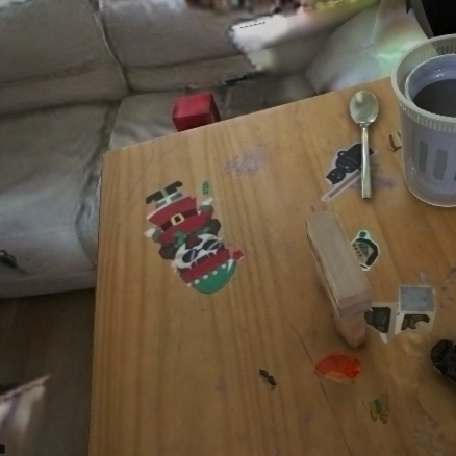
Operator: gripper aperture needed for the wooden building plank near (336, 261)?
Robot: 2.5 centimetres
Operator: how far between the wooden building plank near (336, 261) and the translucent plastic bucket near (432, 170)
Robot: 16.8 centimetres
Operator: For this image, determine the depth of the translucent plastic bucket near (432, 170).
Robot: 45.5 centimetres
